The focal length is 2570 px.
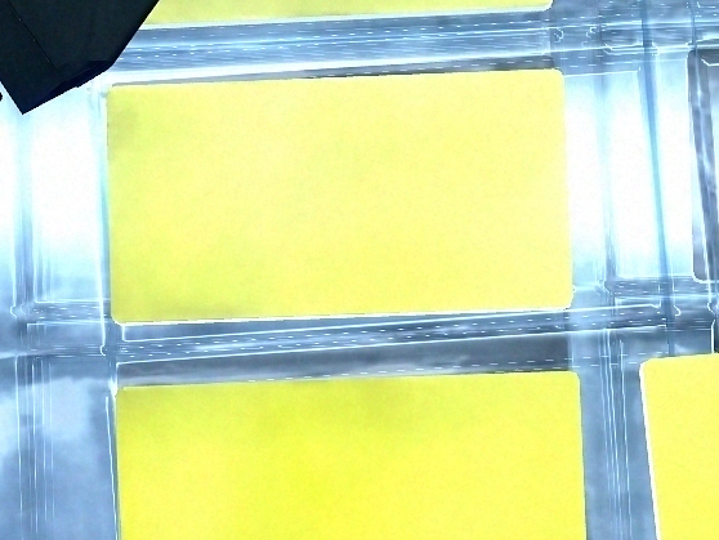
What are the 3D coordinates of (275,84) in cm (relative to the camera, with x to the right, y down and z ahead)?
(-1.9, -4.2, 57.8)

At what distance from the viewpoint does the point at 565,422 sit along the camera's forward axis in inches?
22.25

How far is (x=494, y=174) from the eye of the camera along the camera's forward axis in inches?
22.58

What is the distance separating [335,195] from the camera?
1.883 feet

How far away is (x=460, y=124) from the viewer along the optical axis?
0.575 metres

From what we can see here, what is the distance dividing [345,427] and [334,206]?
49 millimetres

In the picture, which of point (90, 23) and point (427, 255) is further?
point (427, 255)

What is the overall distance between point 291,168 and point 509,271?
0.054 meters

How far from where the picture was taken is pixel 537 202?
0.572 m

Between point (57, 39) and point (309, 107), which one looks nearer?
point (57, 39)

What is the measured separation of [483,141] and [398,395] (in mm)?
60

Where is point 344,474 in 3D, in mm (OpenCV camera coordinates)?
(-3, 45, 565)

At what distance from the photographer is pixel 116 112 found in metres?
0.578

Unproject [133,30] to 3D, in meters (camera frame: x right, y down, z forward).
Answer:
(-0.035, -0.037, 0.401)

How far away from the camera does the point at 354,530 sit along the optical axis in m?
0.564

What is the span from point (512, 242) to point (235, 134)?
67mm

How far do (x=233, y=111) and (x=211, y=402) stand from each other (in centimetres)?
6.6

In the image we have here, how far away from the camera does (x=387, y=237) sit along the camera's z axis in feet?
1.878

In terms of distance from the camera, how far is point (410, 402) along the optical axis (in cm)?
56.7

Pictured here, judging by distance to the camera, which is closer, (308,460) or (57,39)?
(57,39)

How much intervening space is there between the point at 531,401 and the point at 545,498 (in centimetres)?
2.1
